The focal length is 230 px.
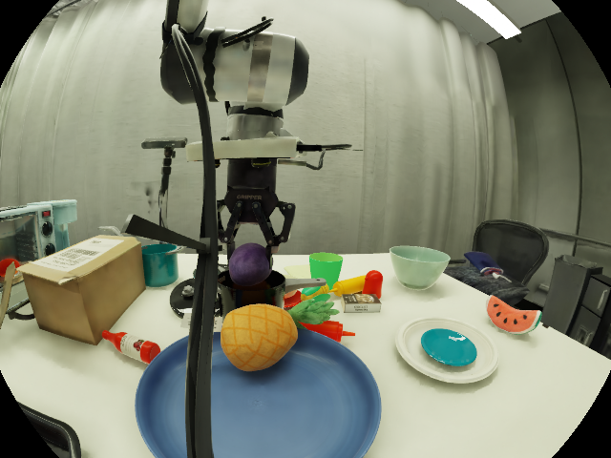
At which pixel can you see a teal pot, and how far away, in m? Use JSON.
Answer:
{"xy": [160, 257], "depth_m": 0.448}

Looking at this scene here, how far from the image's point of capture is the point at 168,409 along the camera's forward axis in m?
0.159

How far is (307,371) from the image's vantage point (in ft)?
0.838

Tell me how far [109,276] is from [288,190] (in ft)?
2.701

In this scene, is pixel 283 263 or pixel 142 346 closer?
pixel 142 346

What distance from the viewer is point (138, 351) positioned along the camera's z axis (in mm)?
213

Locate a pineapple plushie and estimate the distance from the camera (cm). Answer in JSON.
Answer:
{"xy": [265, 332], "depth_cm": 23.8}

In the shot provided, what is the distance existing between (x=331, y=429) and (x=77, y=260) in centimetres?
44.4

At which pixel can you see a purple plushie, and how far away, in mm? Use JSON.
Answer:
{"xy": [252, 272], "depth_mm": 316}

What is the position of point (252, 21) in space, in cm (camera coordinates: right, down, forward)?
(-27.4, -107.3, 83.6)

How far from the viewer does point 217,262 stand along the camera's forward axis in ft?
0.277

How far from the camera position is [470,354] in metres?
0.252

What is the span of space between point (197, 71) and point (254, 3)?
1353 millimetres

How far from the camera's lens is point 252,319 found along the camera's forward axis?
248 mm

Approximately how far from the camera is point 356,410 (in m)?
0.186

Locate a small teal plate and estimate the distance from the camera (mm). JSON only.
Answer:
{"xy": [452, 349], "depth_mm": 274}

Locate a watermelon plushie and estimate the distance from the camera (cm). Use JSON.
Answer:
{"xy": [508, 319], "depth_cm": 29.0}

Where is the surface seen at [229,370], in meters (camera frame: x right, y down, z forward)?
(-0.095, 0.178, 0.243)

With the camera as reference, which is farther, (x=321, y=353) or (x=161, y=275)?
(x=161, y=275)

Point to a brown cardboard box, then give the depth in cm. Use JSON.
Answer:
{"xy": [76, 302], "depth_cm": 20.2}

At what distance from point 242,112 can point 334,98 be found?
0.874m

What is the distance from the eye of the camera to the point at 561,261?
34.39 inches

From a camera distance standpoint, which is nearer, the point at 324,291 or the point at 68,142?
the point at 324,291
